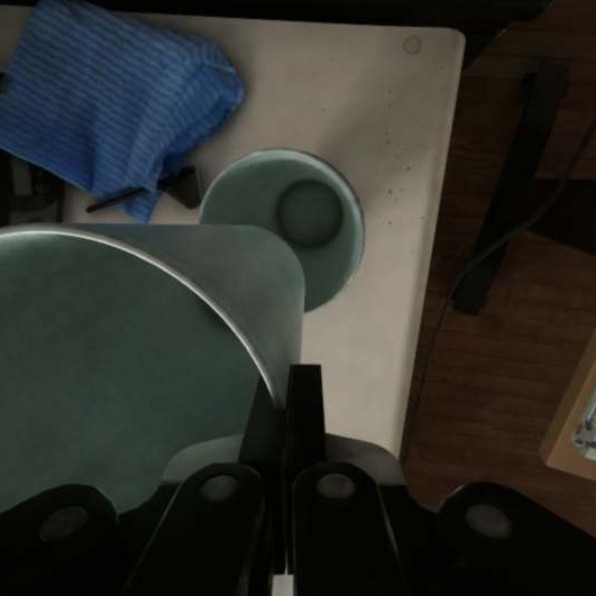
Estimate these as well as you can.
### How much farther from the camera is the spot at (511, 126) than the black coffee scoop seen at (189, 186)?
approximately 79.7 centimeters

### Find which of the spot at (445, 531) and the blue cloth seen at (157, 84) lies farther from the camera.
the blue cloth seen at (157, 84)

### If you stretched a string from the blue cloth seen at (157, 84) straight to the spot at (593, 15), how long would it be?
approximately 122.4 centimeters

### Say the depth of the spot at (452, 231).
approximately 123.4 centimeters

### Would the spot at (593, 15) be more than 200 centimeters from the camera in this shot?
no

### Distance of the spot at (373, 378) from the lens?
approximately 40.3 centimeters

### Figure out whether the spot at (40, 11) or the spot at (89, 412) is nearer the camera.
the spot at (89, 412)

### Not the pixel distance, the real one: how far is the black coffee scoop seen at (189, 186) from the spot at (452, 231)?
approximately 103.2 centimeters

